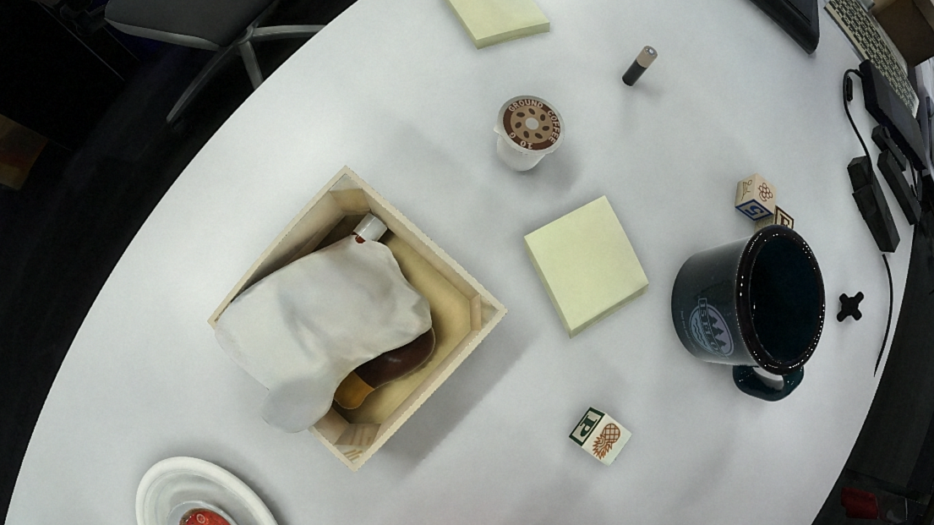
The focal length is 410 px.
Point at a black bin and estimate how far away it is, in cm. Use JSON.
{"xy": [61, 106], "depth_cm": 92.8}
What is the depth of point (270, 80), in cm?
30.8
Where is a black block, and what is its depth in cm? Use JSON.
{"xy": [879, 215], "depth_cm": 28.1}
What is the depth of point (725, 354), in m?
0.237
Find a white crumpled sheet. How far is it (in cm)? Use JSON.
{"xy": [311, 318], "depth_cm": 24.6}
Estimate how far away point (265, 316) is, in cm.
23.1
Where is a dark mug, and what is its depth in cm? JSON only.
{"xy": [734, 315], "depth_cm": 21.0}
